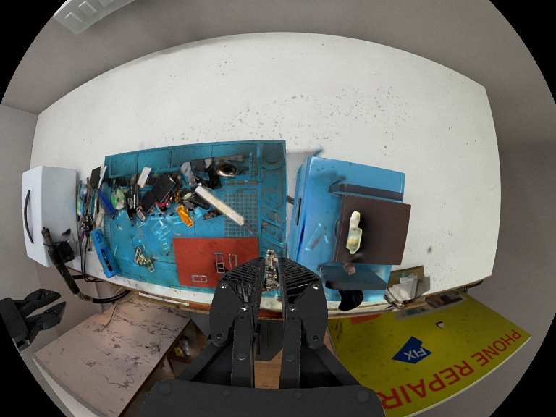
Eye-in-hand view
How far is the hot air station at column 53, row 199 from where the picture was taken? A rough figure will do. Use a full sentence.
The estimated depth of the hot air station at column 53, row 199 from the camera is 29 centimetres.
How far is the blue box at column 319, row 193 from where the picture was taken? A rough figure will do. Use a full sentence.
The estimated depth of the blue box at column 319, row 193 from the camera is 27 centimetres.
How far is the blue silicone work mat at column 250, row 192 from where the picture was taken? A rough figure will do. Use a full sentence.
The estimated depth of the blue silicone work mat at column 250, row 192 from the camera is 37 centimetres.
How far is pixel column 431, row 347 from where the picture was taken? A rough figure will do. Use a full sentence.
The estimated depth of pixel column 431, row 347 from the camera is 50 centimetres.
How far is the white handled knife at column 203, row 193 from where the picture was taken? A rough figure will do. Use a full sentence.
The estimated depth of the white handled knife at column 203, row 193 from the camera is 36 centimetres.
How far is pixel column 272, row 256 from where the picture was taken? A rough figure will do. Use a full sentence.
The estimated depth of pixel column 272, row 256 from the camera is 17 centimetres.
